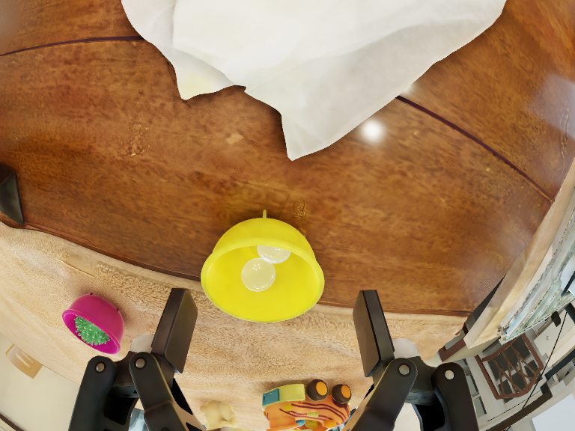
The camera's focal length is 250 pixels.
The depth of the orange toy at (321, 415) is 23 cm.
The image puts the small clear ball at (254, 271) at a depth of 14 cm.
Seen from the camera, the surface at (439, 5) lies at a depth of 6 cm.
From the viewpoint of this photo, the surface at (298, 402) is 22 cm away.
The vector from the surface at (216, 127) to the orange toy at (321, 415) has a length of 31 cm.
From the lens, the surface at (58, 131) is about 10 cm away.
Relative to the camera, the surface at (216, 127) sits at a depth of 11 cm.
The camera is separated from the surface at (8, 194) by 11 cm.
